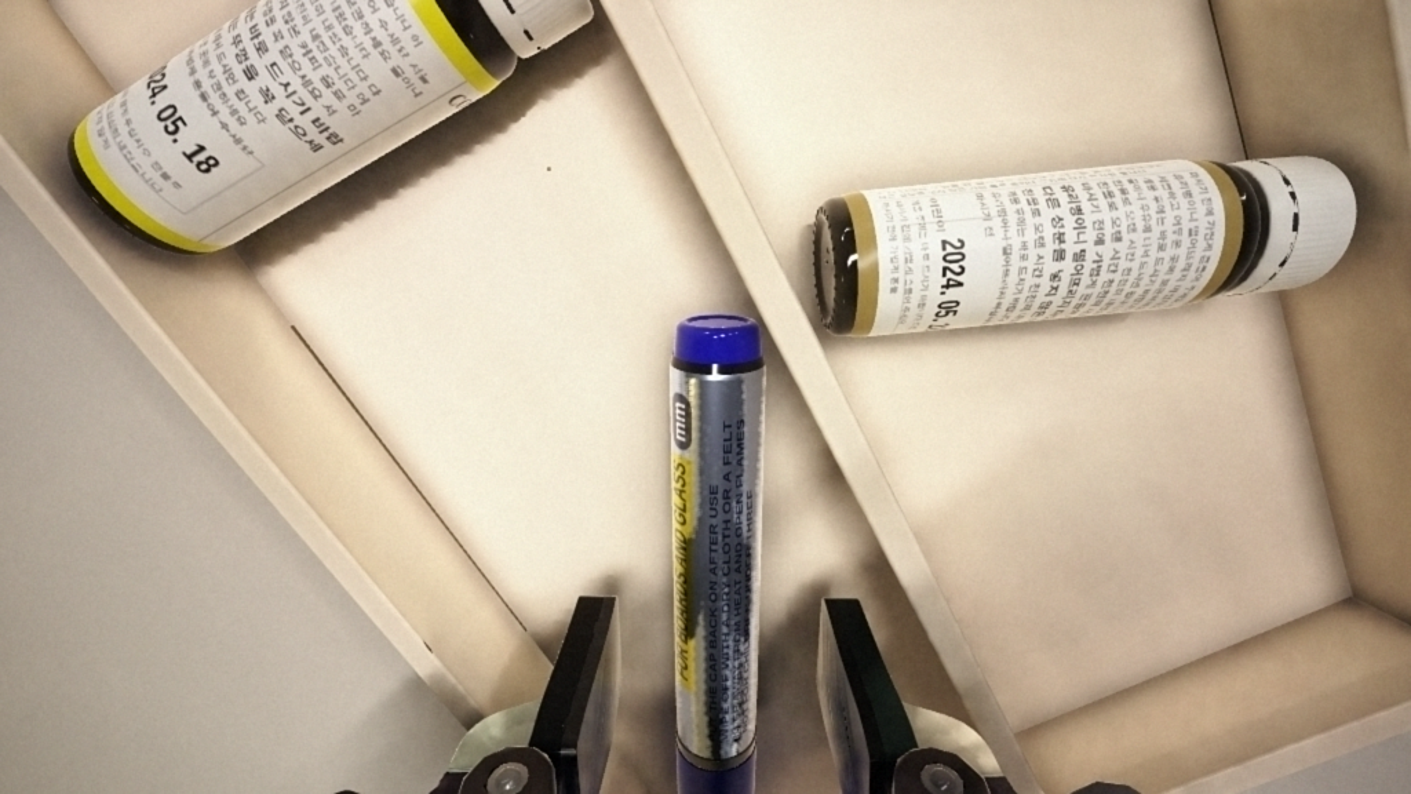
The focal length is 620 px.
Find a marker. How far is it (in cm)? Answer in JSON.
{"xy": [732, 448], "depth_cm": 10.8}
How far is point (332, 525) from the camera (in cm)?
10.6
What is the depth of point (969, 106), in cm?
10.8
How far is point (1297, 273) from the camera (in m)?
0.096
